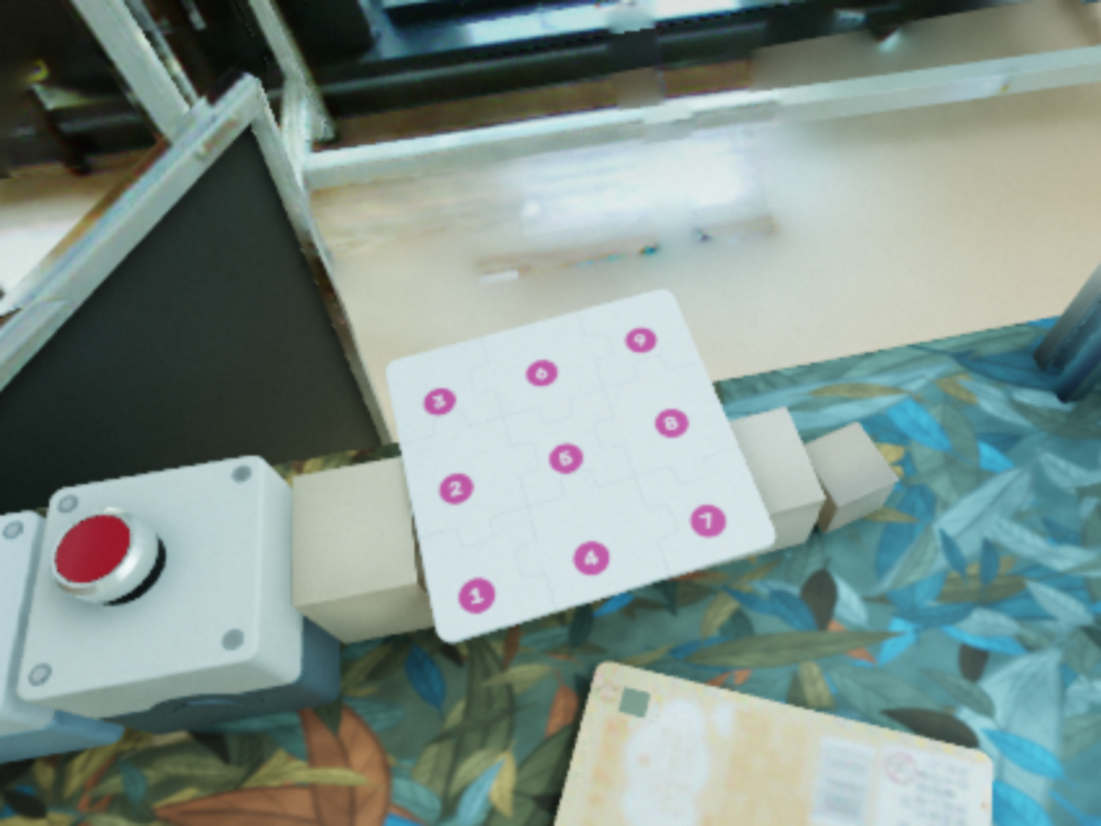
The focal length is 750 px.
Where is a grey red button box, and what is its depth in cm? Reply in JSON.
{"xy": [159, 558], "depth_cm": 24.2}
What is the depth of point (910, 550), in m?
0.308
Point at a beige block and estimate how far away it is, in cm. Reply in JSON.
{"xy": [361, 568], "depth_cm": 26.2}
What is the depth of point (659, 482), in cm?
26.8
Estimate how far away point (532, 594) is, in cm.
25.2
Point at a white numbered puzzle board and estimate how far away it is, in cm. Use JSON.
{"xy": [542, 454], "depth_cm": 27.5}
